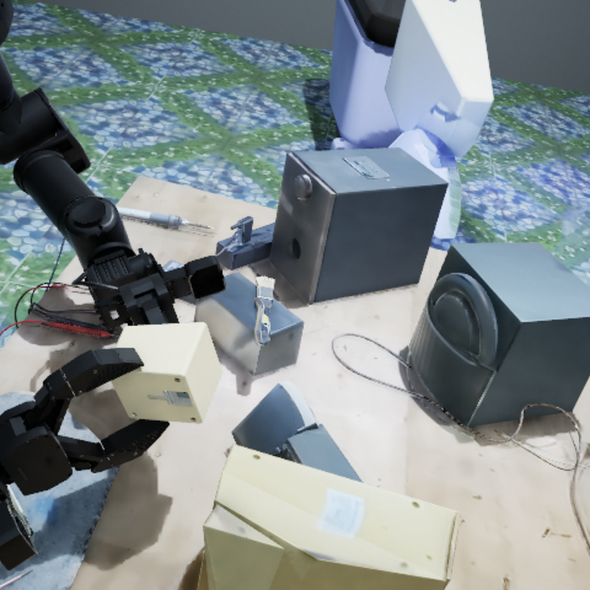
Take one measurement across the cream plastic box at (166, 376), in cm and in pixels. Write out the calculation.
Physical size ≈ 11.2 cm
Edge pixels: (163, 420), (170, 323)
Size in pixels = √((170 - 163)² + (420 - 323)²) = 97 px
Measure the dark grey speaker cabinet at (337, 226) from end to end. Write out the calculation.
Physical size ≈ 30.0 cm
Edge pixels: (274, 229), (437, 222)
Size in pixels = √((437 - 274)² + (229 - 222)²) = 163 px
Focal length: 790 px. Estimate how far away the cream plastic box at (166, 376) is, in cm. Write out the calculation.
Depth = focal length · physical size / size in pixels = 790 · 11.2 / 97 = 91.2 cm
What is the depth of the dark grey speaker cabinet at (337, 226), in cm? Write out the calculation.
Depth = focal length · physical size / size in pixels = 790 · 30.0 / 163 = 145.4 cm
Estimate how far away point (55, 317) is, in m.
1.205
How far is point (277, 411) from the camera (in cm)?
104.6
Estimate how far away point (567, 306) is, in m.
1.204
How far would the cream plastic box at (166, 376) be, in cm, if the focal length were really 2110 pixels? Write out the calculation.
Depth = focal length · physical size / size in pixels = 2110 · 11.2 / 97 = 243.6 cm
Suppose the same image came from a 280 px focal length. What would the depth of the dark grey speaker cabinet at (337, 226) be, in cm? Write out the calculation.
Depth = focal length · physical size / size in pixels = 280 · 30.0 / 163 = 51.5 cm
